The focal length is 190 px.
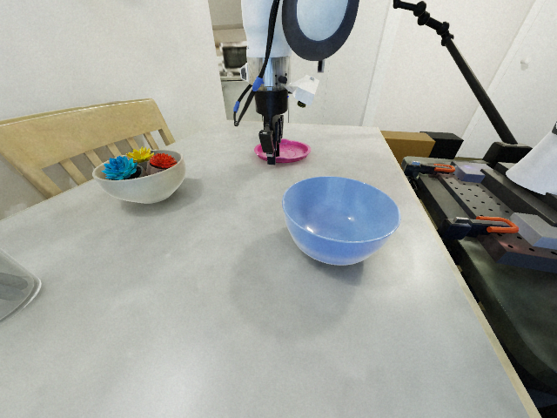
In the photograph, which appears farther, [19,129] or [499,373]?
[19,129]

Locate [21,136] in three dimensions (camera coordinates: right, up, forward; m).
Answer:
(-0.534, 0.151, 0.399)

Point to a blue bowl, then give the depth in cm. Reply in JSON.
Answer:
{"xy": [329, 231], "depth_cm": 31.0}

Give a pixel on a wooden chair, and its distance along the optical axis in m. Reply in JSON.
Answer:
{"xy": [29, 144], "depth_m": 0.408}

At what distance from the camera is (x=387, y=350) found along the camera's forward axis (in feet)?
0.601

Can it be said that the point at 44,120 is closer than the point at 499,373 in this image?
No

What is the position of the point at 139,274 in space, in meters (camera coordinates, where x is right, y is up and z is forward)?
(-0.184, -0.087, 0.254)

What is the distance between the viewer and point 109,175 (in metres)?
0.314

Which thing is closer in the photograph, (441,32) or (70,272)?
(70,272)

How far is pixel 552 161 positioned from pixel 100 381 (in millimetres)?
666

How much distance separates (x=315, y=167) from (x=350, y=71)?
1.826m

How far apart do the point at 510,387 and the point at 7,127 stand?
0.828 m

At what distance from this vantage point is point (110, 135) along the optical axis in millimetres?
561

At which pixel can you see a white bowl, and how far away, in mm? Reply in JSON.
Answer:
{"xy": [159, 190], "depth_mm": 347}

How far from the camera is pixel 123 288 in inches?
9.38

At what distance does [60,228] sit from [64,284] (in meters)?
0.149

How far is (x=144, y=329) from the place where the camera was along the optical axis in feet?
0.658

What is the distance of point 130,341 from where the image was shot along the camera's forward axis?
192 mm

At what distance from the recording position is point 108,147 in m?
0.560

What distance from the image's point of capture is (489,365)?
0.568 ft
